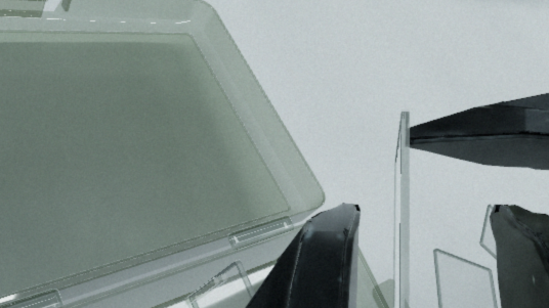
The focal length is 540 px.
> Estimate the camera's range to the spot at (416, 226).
~12.2 in
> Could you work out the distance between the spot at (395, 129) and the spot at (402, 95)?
~1.4 in
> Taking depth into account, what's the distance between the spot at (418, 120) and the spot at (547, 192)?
~5.8 in
